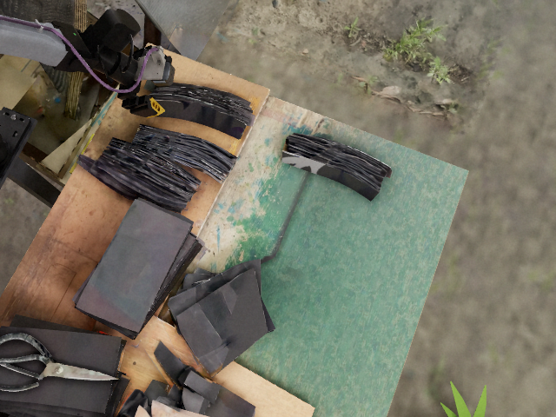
Depth estimate for the steel scissors at 75,372, please. Measure in m.
=> 1.05
Tell me how far it is between the steel scissors at 75,372 and the spot at pixel 234,140. Measure in m.
=> 0.57
So how far away from us is the spot at pixel 225,351 in this picture? Measure in m.
=> 1.12
Taking depth into account, what's the distance between the spot at pixel 225,351 and the spot at pixel 270,399? Measure in m.
=> 0.13
